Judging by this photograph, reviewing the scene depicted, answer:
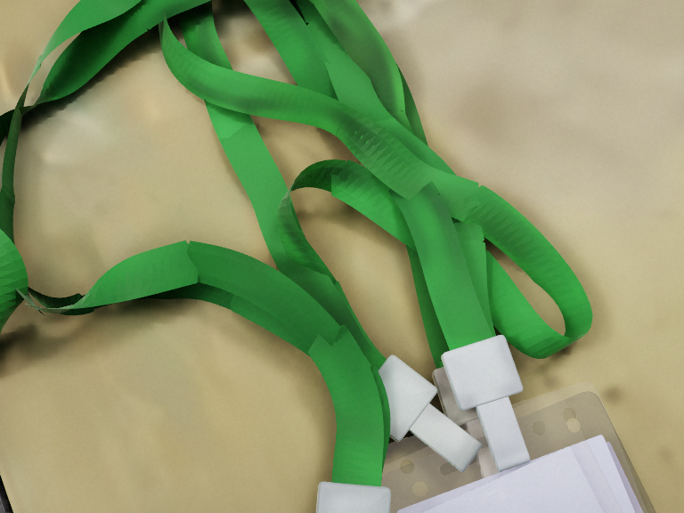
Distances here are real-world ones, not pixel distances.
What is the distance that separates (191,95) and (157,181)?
0.04 meters

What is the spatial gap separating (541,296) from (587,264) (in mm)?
20

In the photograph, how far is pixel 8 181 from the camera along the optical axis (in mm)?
271

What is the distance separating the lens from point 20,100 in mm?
270

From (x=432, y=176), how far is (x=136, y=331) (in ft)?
0.38

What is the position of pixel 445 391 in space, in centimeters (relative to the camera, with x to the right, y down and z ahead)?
(3.4, 4.4, 24.0)

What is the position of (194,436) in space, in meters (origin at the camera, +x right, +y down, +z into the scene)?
(-0.049, 0.060, 0.246)

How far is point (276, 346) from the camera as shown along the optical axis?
254 millimetres

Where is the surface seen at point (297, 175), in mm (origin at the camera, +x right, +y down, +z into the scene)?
(-17, -30, 273)

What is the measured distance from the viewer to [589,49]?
0.28 meters

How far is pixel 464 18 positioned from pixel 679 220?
111mm

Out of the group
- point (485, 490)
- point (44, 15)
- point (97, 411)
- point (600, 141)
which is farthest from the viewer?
point (44, 15)

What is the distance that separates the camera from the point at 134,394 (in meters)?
0.25

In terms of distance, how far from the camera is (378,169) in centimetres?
25.5

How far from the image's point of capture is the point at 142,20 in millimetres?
281

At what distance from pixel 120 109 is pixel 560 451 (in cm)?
19.9

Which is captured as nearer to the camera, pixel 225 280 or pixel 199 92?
pixel 225 280

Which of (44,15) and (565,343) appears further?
(44,15)

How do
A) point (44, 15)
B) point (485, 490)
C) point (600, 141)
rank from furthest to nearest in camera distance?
point (44, 15)
point (600, 141)
point (485, 490)

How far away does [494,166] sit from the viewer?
27.1 cm

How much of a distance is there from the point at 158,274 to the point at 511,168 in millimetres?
131

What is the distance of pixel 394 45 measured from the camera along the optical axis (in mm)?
288
